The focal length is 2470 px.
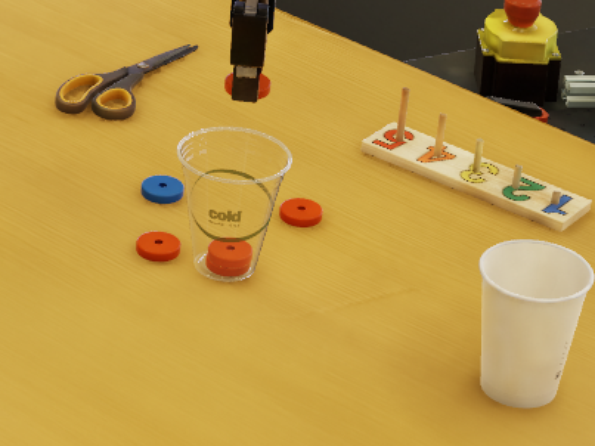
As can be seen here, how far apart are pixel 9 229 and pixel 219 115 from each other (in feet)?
0.96

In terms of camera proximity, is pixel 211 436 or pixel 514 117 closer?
pixel 211 436

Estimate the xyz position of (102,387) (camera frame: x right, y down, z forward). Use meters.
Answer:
(-0.151, 0.128, 1.915)

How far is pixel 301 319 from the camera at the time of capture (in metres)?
2.02

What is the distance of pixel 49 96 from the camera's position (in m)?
2.32

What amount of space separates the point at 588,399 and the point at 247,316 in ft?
0.93

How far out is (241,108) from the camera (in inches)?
91.91

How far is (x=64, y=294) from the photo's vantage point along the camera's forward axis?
6.644 feet

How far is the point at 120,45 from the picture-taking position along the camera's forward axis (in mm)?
2428

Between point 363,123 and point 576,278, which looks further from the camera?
point 363,123

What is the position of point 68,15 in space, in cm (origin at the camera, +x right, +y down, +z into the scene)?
(-23.0, -20.8, 247.5)

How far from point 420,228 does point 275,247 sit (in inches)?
5.39

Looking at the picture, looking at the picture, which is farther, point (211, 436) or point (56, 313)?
point (56, 313)

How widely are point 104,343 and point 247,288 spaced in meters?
0.15

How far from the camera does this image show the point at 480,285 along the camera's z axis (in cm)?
209.6

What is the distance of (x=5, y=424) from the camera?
1.86m

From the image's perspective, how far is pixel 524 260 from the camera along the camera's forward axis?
77.07 inches
